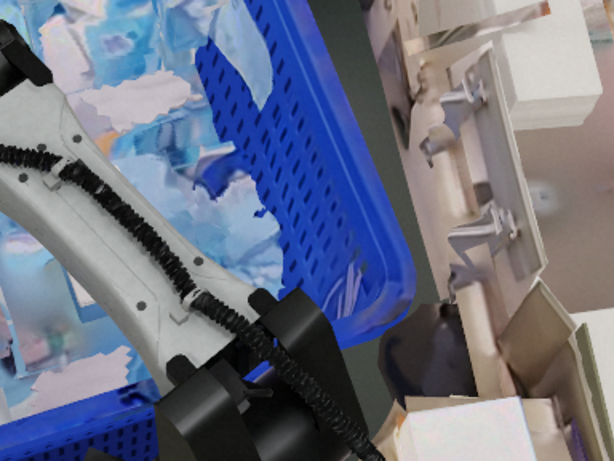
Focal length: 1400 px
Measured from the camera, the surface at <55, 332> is 1.54 m away.
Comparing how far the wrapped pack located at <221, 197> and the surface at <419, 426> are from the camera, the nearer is the surface at <419, 426>.
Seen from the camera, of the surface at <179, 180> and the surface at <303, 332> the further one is the surface at <179, 180>.
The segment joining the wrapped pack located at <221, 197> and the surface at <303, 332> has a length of 0.95 m.
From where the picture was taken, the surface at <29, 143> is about 0.71 m away.
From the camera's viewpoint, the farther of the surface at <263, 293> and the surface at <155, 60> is the surface at <155, 60>.
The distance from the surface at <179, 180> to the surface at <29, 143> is 0.96 m.
